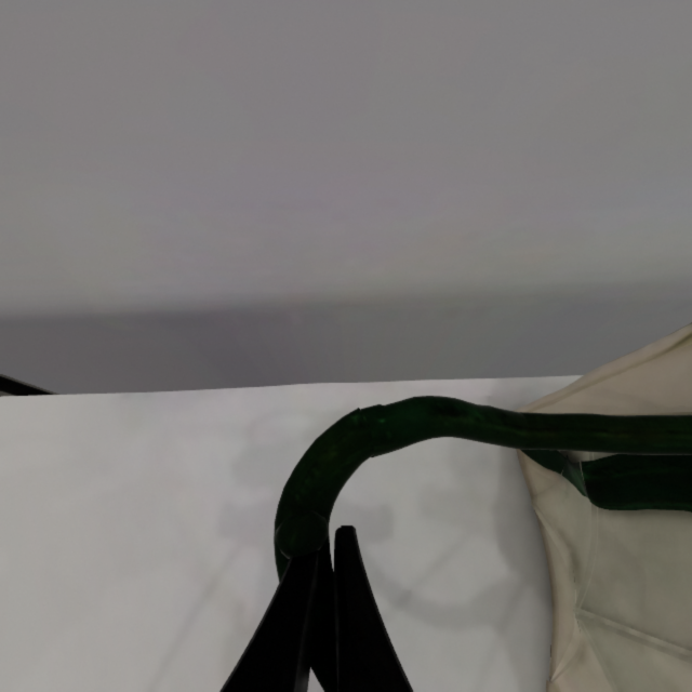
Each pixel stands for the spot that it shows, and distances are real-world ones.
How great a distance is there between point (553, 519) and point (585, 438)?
215mm

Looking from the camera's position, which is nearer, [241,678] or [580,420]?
[241,678]

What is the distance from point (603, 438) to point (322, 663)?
0.374 ft

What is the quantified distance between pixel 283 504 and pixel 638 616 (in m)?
0.200

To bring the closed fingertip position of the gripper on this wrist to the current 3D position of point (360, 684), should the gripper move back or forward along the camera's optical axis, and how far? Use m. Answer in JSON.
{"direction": "back", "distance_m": 0.046}

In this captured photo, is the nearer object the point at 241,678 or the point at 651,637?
the point at 241,678

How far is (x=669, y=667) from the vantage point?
0.145m

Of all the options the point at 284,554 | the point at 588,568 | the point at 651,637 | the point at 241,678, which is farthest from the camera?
the point at 588,568

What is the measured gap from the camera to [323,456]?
0.098 meters

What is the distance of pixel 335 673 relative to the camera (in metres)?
0.090

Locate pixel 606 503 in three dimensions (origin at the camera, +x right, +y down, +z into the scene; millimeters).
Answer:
(163, 98, 200)

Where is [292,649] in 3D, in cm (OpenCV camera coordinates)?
(-1.2, 6.8, 7.1)

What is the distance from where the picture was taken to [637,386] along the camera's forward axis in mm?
180

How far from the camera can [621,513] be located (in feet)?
0.628

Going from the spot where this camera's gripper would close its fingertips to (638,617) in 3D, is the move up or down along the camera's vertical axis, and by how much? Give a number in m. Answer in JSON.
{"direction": "down", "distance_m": 0.068}

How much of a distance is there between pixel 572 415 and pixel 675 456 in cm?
9.6

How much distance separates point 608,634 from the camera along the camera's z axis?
0.177m

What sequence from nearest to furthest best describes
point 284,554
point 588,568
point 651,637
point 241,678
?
point 241,678 < point 284,554 < point 651,637 < point 588,568

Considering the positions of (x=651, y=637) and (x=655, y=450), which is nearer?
(x=655, y=450)

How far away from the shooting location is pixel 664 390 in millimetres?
162

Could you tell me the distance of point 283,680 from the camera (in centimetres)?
6.5

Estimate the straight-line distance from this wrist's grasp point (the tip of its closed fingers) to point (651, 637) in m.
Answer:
0.170

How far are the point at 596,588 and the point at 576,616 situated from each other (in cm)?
2.2

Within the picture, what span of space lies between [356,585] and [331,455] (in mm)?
34

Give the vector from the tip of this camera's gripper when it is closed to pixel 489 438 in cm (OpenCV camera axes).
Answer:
(5.6, -3.8, 0.1)

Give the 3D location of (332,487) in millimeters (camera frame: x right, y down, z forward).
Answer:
(-4, 44, 100)

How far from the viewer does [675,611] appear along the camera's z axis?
0.147 metres
